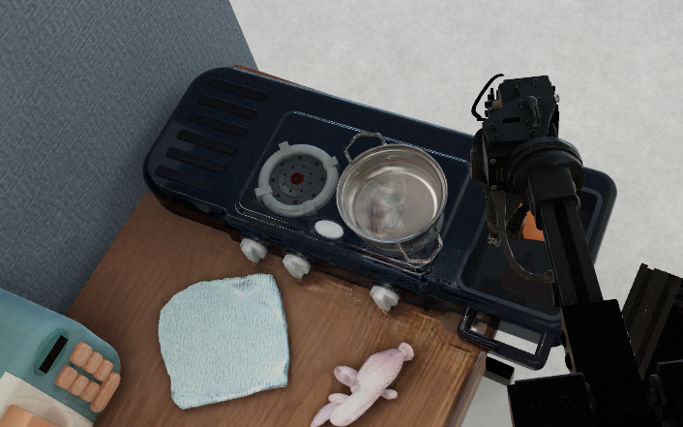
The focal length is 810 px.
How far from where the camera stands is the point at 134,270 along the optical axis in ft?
2.749

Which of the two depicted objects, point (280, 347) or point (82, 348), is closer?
point (82, 348)

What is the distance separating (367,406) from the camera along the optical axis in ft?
2.352

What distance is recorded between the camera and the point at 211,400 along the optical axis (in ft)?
2.475

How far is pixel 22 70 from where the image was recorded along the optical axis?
0.693 meters

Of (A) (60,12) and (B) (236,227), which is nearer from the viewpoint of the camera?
(A) (60,12)

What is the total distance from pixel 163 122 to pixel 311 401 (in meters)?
0.362

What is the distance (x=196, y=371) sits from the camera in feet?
2.526

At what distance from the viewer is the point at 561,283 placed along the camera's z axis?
42.4 centimetres

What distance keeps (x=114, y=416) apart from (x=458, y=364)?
1.072 ft

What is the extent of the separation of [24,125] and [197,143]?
7.15 inches

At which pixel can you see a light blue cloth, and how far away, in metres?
(242, 335), 0.779 metres

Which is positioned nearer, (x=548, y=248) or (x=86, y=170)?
(x=548, y=248)

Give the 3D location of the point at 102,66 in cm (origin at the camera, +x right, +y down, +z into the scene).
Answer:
(-23.2, -14.2, 78.3)

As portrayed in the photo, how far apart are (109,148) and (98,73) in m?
0.088

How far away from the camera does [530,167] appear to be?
48.8 centimetres

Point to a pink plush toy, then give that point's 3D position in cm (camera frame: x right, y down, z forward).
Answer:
(350,407), at (0.8, 17.1, 71.7)

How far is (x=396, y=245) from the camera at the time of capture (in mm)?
717

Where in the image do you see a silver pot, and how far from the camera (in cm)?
(395, 193), 76.1 cm

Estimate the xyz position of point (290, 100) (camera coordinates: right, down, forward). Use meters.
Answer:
(-0.054, -0.120, 0.851)
